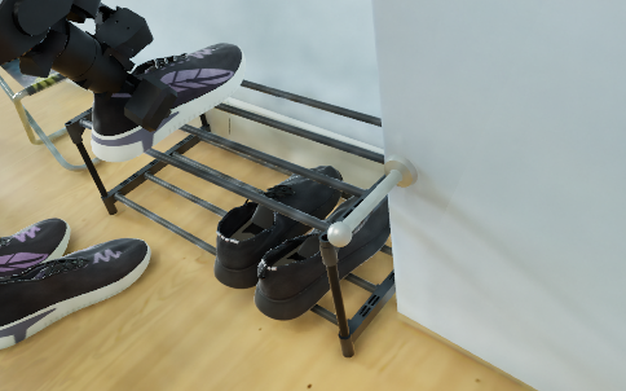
the folding stool @ (10, 66) distance from lens	113.6 centimetres
est. distance the folding stool @ (10, 66) to the point at (43, 360)	65.2 centimetres
deeper object, the point at (40, 386) vs the point at (42, 196)	the point at (42, 196)
the point at (392, 156) observed depth	60.4 centimetres
the point at (43, 360) z distance from camera	81.7 centimetres
the point at (114, 51) to the point at (42, 196) dist	60.4 centimetres
